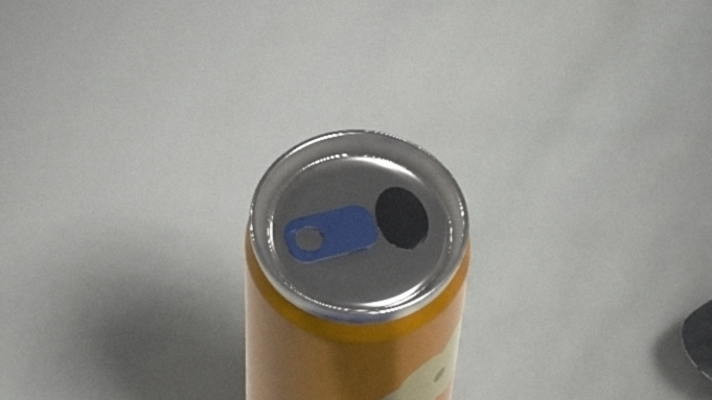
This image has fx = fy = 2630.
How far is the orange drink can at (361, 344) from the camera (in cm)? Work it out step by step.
Physical span ~ 5.6 cm
Endpoints: (245, 344), (457, 344)
Span in the image = 457 - 245 = 212 px
Distance from the camera = focal length * physical span / span in the image = 2630 * 5.6 / 212 = 69.5 cm
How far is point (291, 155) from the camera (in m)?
0.672
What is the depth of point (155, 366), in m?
0.806
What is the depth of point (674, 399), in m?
0.817
